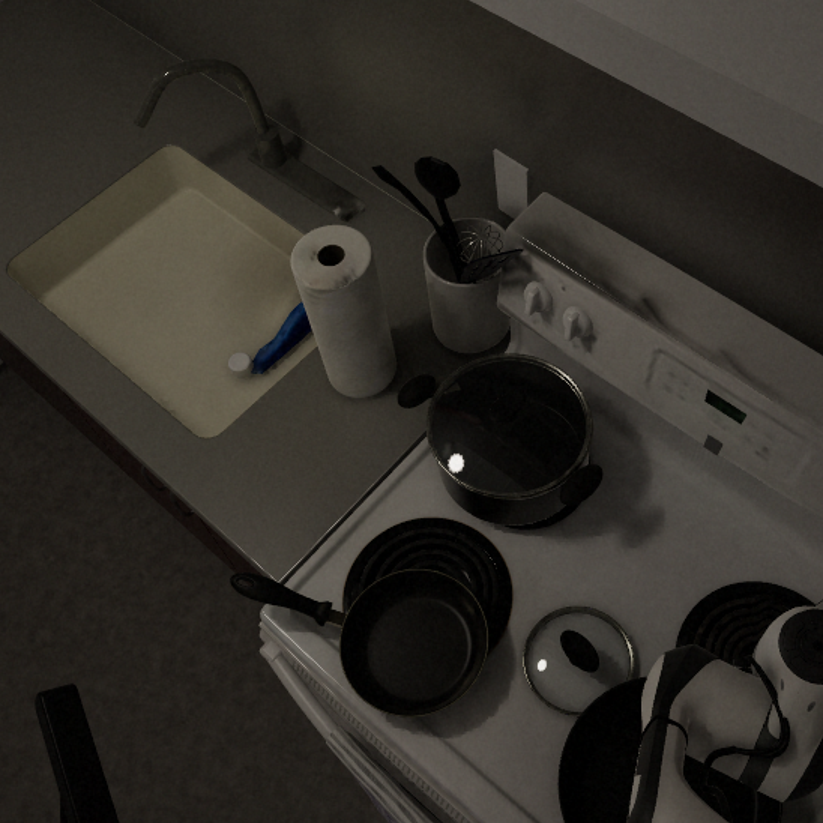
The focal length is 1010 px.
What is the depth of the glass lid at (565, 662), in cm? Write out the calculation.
Physical span ≈ 14.6 cm
Opposite edges: (530, 687), (620, 626)
Span in the image = √((620 - 530)² + (687 - 626)²) = 109 px
Depth = focal length × physical span / span in the image = 1010 × 14.6 / 109 = 135.3 cm
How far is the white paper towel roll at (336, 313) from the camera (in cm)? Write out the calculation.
Physical span ≈ 10.8 cm
Opposite edges: (309, 319), (384, 303)
Span in the image = √((384 - 309)² + (319 - 303)²) = 77 px
Depth = focal length × physical span / span in the image = 1010 × 10.8 / 77 = 141.7 cm
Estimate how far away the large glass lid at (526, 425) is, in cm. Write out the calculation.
Physical span ≈ 22.8 cm
Opposite edges: (426, 425), (591, 425)
Span in the image = 591 - 426 = 165 px
Depth = focal length × physical span / span in the image = 1010 × 22.8 / 165 = 139.6 cm
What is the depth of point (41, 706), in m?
0.932
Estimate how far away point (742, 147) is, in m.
1.120
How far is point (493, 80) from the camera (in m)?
1.347
